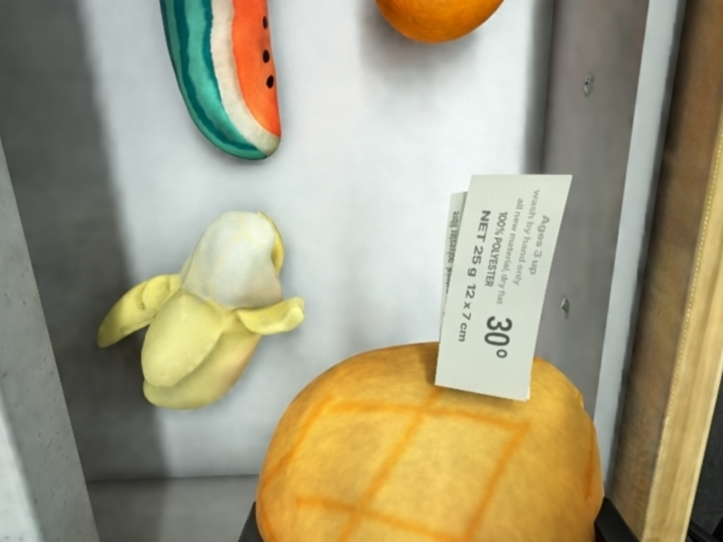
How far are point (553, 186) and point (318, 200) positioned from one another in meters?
0.205

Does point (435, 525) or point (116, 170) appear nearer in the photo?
point (435, 525)

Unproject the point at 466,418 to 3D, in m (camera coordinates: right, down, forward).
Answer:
(0.022, 0.031, 0.105)

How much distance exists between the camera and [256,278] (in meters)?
0.251

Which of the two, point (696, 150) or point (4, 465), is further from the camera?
point (696, 150)

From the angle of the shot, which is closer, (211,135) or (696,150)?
(696,150)

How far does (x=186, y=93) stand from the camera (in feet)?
0.789

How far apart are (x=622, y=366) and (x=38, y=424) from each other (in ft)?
0.718

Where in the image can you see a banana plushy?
[191,322]

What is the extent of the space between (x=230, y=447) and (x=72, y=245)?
15.4cm

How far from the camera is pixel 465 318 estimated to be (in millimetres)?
103

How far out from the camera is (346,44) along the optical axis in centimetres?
26.9

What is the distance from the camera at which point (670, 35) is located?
0.181 meters

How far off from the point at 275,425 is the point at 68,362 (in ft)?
0.430

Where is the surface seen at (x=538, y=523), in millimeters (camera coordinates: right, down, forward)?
(35, 49, 95)

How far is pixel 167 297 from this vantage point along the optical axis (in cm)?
26.2

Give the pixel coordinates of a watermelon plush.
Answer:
(233,44)

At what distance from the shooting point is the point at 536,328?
9.9cm

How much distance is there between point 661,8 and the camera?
0.179m
